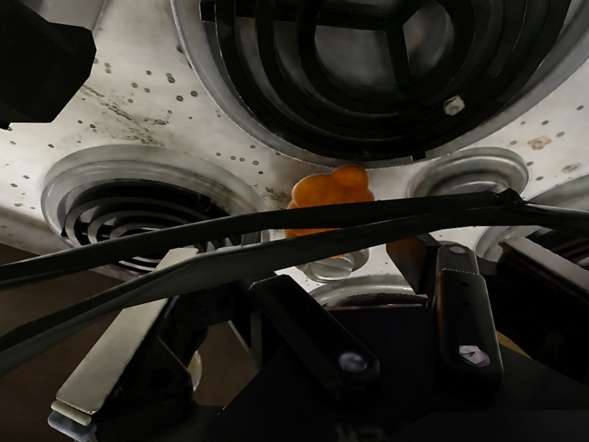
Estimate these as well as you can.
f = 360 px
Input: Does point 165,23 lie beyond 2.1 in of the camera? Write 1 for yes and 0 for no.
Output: 1
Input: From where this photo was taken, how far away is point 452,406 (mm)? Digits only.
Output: 72
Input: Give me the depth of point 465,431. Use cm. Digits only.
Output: 4.1
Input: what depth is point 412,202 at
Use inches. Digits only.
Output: 2.3
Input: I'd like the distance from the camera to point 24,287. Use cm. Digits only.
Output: 23.8
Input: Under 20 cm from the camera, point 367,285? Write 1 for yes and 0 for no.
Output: 0
